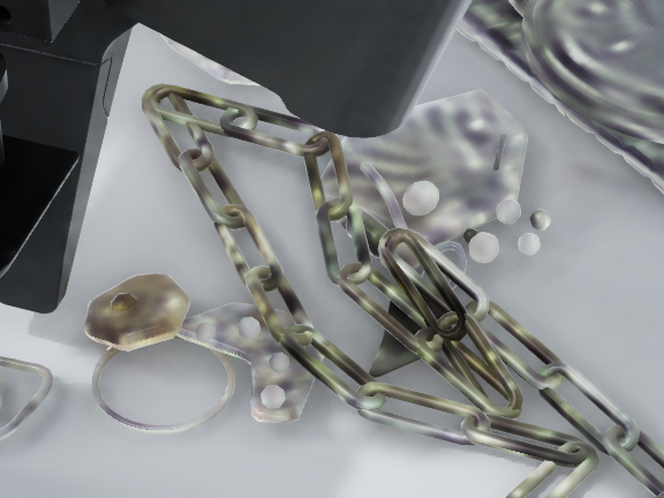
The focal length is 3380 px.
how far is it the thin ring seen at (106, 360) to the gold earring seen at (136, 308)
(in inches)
approx. 0.4 in

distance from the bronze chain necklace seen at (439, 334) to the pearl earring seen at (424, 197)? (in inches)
approx. 1.2 in

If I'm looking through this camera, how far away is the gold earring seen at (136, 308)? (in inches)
approx. 21.2 in

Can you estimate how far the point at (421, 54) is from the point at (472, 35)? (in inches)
approx. 6.8 in

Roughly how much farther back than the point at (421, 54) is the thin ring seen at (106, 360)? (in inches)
approx. 4.4 in

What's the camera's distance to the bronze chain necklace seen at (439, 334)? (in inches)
approx. 21.0 in

